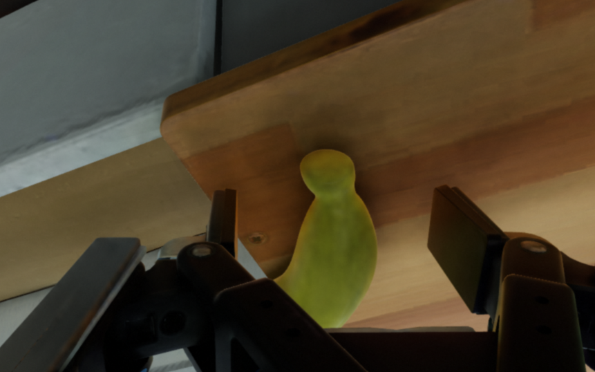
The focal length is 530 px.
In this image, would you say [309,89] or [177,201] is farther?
[177,201]

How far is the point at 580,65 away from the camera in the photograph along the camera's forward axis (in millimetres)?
155

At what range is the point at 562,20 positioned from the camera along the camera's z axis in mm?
144

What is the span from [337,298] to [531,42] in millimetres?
91

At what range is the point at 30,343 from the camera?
0.268 feet

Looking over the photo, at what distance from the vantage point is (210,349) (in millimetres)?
123

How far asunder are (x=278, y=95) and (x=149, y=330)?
0.239 feet

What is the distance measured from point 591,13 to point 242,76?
0.092 meters

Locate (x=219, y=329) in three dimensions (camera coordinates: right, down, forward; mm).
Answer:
(-15, 27, 101)

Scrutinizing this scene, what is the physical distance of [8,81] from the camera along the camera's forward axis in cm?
22.3

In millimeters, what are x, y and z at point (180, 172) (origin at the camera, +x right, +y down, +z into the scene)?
(-66, -8, 295)

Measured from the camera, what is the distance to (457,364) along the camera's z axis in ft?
0.302

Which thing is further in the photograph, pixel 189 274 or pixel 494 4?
pixel 494 4

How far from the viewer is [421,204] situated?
19.1 centimetres

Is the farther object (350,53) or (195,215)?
(195,215)

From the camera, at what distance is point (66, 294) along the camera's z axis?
0.095 metres

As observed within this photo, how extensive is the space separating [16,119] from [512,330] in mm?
184
